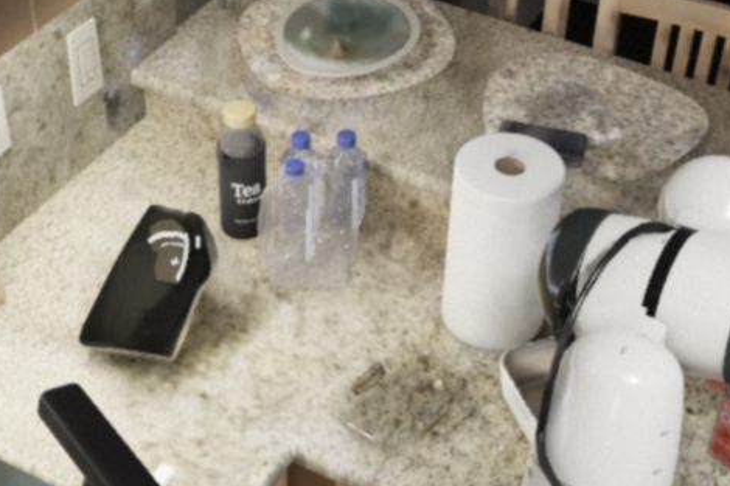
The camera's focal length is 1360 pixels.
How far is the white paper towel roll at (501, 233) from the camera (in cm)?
194.6
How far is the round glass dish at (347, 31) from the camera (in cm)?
231.0
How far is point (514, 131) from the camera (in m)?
2.107
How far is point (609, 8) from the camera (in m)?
2.346
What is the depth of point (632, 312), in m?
1.042
